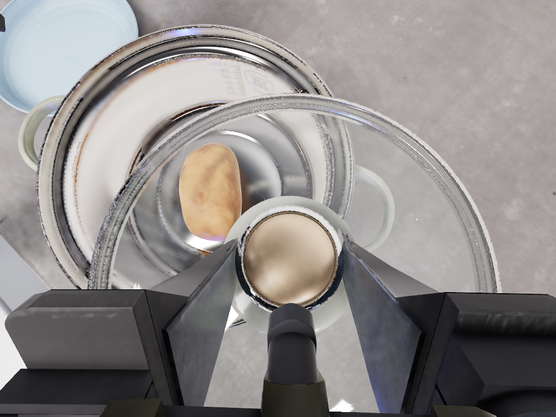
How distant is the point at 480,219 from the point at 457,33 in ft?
1.097

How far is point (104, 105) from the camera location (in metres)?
0.235

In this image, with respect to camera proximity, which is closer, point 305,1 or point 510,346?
point 510,346

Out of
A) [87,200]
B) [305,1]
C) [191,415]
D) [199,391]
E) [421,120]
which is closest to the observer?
[191,415]

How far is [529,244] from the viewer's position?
324mm

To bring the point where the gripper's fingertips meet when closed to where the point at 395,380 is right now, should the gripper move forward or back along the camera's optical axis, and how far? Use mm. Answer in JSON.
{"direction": "back", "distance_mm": 59}

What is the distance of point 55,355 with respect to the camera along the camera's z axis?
2.37 inches

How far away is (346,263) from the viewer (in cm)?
11.8

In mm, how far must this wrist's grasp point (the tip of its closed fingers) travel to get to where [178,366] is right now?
74

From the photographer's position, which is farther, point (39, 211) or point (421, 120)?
point (421, 120)

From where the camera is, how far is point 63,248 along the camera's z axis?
0.208 meters

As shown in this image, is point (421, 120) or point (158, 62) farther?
point (421, 120)

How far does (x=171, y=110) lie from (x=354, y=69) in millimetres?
235

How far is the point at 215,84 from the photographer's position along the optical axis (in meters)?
0.278

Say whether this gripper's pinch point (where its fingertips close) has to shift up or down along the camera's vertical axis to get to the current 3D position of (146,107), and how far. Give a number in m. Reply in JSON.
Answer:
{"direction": "up", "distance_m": 0.116}

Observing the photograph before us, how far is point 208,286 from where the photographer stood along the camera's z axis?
90 millimetres

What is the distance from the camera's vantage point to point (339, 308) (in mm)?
133

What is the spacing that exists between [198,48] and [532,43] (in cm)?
42.4

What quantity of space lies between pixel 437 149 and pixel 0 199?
54.4cm

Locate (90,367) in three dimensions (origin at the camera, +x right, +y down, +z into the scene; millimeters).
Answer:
(-41, 35, 61)

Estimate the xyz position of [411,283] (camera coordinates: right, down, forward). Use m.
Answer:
(0.041, 0.023, 0.086)

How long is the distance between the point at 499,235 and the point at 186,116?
0.381 m

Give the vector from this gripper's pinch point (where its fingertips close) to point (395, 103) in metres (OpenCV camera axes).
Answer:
(0.144, -0.151, 0.221)

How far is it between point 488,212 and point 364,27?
28.2 cm

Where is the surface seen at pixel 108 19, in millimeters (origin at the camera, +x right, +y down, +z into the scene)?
(-231, -258, 385)

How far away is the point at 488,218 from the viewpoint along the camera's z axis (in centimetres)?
33.0

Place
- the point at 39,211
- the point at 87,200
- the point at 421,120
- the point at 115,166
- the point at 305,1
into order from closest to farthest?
1. the point at 39,211
2. the point at 87,200
3. the point at 115,166
4. the point at 421,120
5. the point at 305,1
